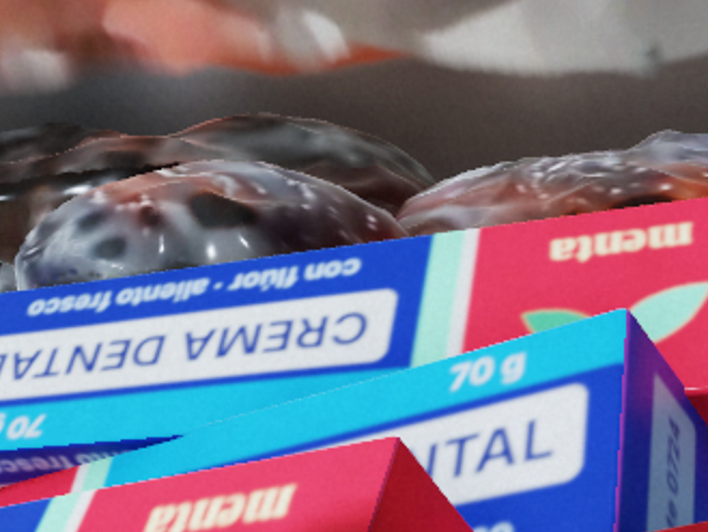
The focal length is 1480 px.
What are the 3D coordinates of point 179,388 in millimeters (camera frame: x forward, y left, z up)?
(234, 28, -19)

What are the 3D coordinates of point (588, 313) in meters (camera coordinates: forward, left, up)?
(0.216, -0.034, -0.007)

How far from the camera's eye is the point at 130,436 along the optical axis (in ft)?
0.758

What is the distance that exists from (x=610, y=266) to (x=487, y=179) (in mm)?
82

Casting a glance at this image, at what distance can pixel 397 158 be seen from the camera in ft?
1.158

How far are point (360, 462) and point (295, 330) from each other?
3.00 inches

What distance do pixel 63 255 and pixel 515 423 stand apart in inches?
4.27

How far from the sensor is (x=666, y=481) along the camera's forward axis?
18.6 centimetres

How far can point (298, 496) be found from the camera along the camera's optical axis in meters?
0.161

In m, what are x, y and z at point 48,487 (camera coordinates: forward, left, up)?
(0.239, 0.050, -0.036)

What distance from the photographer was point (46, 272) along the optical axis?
0.267m

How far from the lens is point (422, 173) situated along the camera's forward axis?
1.169 ft

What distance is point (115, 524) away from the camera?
0.176 meters

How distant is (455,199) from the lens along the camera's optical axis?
0.972ft

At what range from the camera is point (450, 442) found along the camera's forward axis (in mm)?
193
